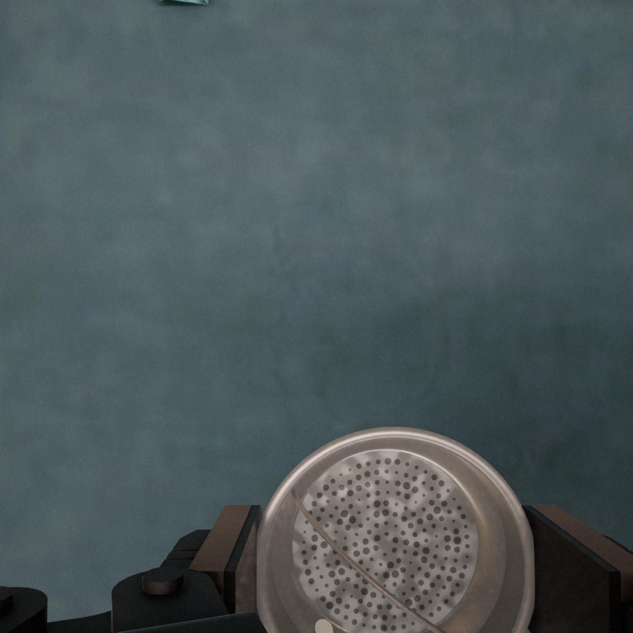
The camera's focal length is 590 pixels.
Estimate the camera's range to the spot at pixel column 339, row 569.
12.1 cm.
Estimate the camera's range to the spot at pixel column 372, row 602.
12.0 cm.
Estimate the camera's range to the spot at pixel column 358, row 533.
12.1 cm.
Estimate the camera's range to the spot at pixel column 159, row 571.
7.3 cm.
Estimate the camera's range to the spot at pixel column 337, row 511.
12.1 cm.
